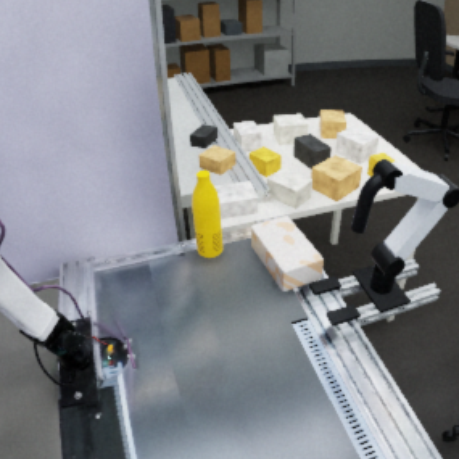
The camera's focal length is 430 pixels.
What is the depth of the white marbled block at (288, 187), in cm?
128.1
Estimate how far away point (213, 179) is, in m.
1.292
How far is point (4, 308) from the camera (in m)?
0.541
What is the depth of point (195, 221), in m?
0.946
